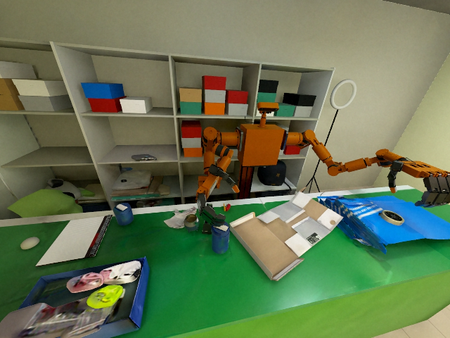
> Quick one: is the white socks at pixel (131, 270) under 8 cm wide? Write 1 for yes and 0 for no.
1
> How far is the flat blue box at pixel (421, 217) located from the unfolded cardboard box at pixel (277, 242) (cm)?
96.0 cm
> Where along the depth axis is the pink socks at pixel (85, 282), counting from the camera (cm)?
53.0 cm
